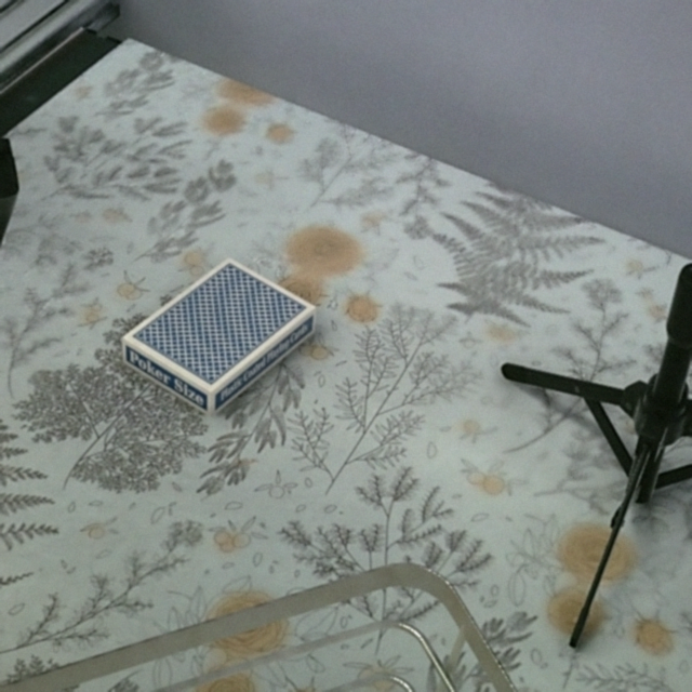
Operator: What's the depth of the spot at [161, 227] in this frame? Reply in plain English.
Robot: The spot at [161, 227] is at a depth of 39.8 inches.
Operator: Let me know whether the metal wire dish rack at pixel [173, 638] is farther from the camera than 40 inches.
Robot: no
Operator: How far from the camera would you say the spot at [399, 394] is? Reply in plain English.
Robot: The camera is separated from the spot at [399, 394] by 36.3 inches.
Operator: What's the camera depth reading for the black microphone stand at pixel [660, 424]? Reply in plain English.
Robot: The estimated depth of the black microphone stand at pixel [660, 424] from the camera is 32.3 inches.
